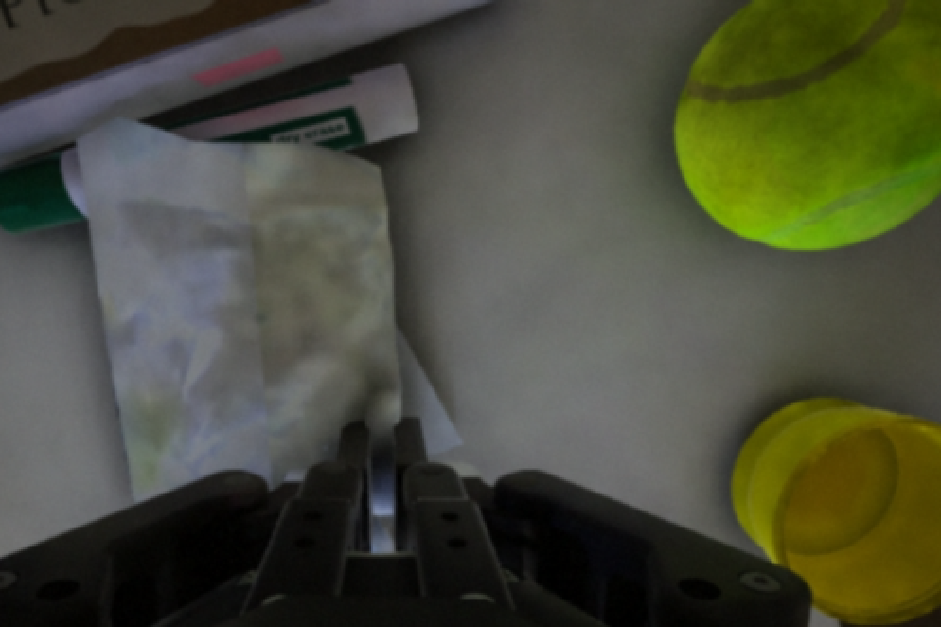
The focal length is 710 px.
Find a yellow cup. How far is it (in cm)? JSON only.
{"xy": [830, 476], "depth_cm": 22.0}
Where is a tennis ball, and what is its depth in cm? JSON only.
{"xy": [807, 175], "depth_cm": 15.3}
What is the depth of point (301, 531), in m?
0.114
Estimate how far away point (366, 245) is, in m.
0.186
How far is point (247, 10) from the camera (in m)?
0.148
